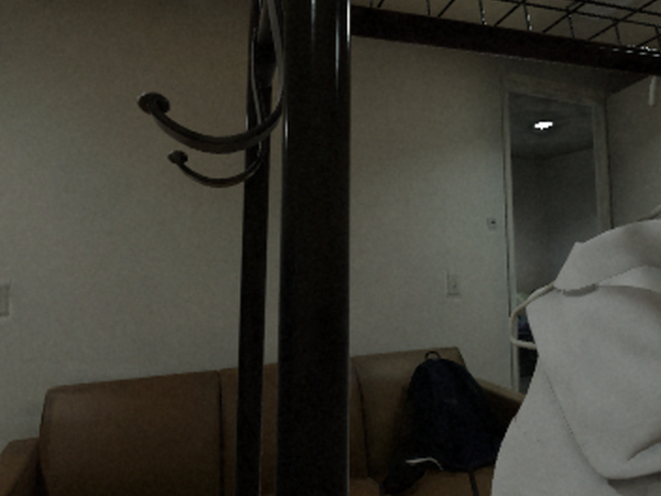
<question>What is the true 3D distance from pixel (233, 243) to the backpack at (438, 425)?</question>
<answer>45.3 inches</answer>
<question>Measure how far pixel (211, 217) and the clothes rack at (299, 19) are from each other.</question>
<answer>74.8 inches</answer>
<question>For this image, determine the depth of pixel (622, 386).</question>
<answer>13.2 inches</answer>
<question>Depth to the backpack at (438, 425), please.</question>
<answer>71.7 inches</answer>
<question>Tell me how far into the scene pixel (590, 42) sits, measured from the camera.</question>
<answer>10.6 inches</answer>
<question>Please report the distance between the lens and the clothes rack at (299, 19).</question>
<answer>4.5 inches</answer>
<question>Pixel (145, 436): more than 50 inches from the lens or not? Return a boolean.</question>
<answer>true</answer>
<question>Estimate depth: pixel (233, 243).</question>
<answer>77.7 inches</answer>
